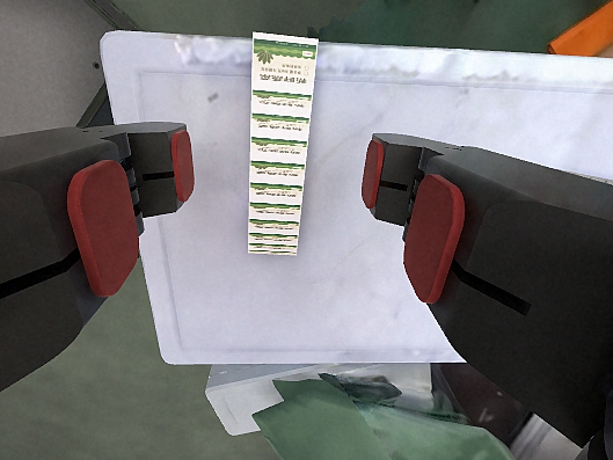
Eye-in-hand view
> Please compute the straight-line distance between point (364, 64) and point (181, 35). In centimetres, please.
Approximately 15.6 cm.
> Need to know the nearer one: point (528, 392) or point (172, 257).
Point (528, 392).
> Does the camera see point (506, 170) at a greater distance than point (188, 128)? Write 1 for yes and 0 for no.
0
